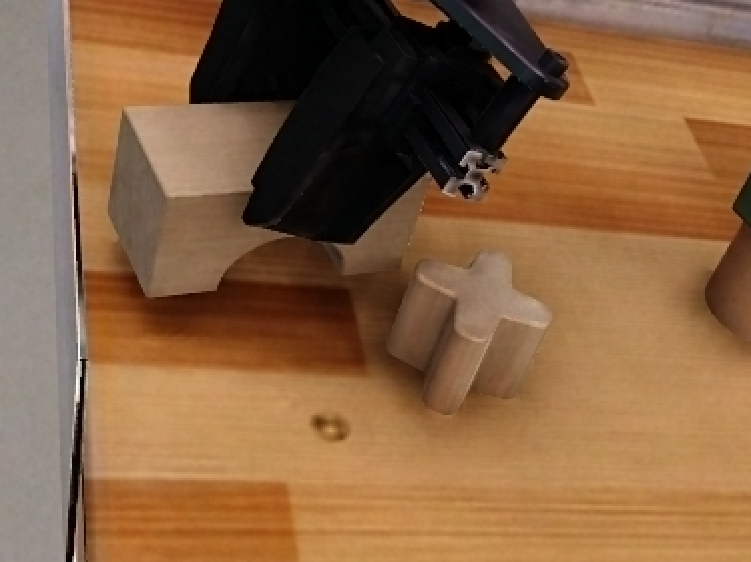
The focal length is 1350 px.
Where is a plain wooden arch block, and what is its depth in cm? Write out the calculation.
Location: (189, 209)
Edge pixels: (202, 104), (202, 291)
Span in pixels = 291 - 104 = 187 px
Physical span ≈ 3.9 cm
Distance = focal length × physical span / span in pixels = 1350 × 3.9 / 187 = 28.2 cm
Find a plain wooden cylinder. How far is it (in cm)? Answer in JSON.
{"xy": [743, 306], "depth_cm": 34.3}
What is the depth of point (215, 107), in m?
0.284
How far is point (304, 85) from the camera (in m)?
0.293
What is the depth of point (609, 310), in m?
0.340
